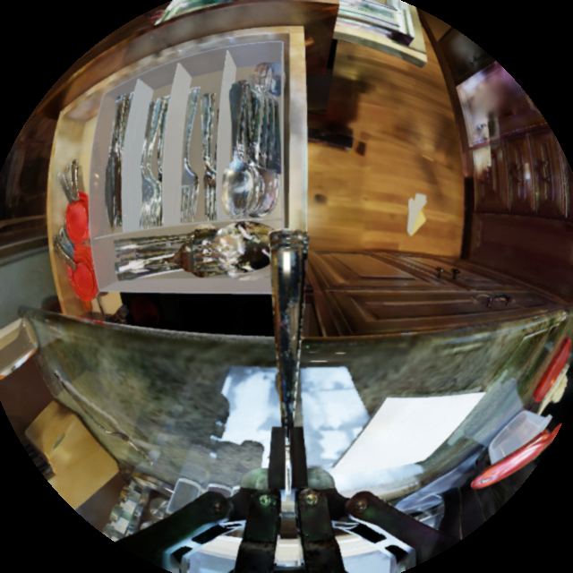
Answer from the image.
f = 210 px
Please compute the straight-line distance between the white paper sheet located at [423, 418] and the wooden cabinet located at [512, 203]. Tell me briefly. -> Approximately 1124 mm.
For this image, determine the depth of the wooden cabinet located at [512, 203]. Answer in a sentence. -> I'd estimate 530 mm.
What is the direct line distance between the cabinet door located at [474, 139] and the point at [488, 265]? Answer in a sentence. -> That's roughly 717 mm.
